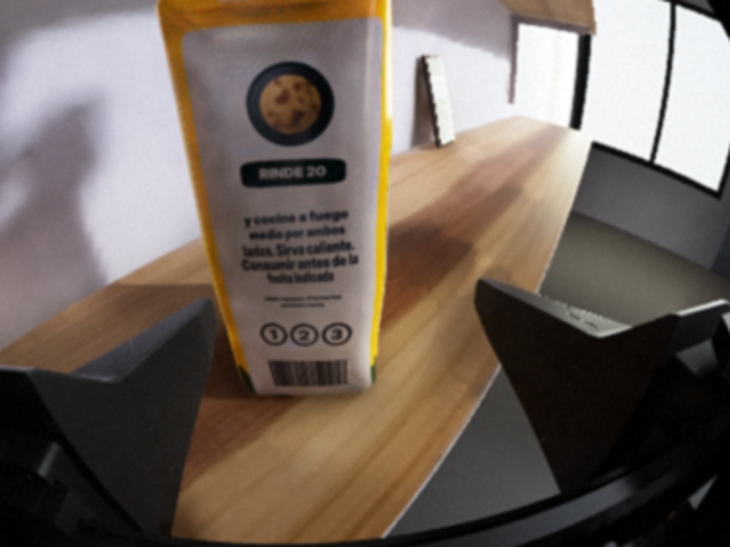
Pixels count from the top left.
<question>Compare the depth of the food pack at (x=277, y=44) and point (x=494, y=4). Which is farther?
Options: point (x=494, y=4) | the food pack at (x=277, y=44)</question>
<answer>point (x=494, y=4)</answer>
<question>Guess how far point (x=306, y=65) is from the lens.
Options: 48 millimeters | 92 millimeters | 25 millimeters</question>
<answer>92 millimeters</answer>
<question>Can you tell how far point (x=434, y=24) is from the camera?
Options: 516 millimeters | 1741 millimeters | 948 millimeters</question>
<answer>516 millimeters</answer>
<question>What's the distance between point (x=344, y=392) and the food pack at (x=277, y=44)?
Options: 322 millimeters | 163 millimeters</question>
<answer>163 millimeters</answer>
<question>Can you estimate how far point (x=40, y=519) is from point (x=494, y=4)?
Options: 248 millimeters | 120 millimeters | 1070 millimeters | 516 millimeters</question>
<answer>1070 millimeters</answer>
